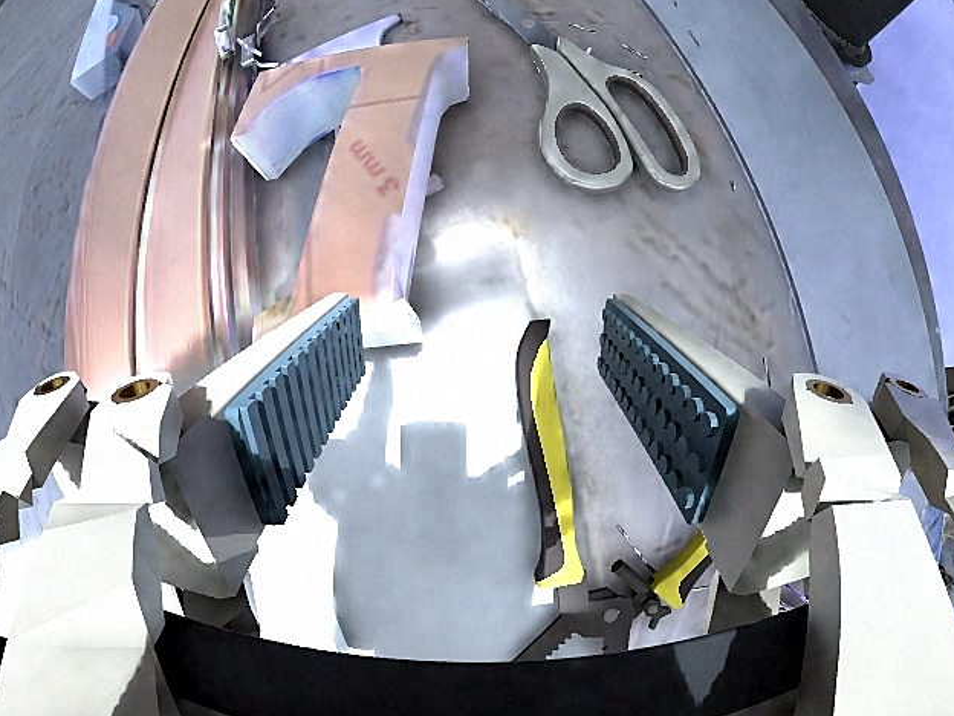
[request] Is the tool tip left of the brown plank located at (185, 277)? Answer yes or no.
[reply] No
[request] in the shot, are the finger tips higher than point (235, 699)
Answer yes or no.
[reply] Yes
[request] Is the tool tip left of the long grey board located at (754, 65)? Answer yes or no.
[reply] Yes
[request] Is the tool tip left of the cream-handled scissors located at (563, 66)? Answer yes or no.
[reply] Yes
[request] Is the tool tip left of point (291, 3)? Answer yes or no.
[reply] No
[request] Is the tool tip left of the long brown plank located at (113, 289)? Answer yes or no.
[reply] No
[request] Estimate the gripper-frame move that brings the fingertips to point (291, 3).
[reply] Left by 12.0 cm, up by 17.4 cm, forward by 15.8 cm
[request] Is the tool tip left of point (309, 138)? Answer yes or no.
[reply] No
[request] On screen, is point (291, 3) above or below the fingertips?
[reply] Above
